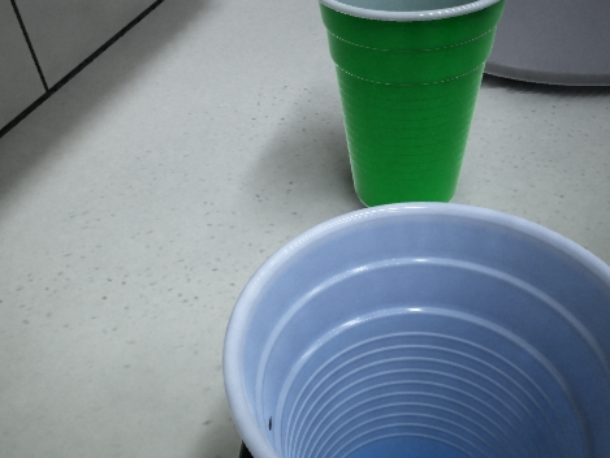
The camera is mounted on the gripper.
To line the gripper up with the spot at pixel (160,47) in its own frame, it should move 15.3 cm left and 13.1 cm up.
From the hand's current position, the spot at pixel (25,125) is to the left.
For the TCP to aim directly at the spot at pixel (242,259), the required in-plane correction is 6.5 cm left and 0.5 cm up.
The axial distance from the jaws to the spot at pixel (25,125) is 29.8 cm.
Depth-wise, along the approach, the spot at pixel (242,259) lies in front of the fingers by 16.3 cm.
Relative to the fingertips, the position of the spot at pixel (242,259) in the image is higher.
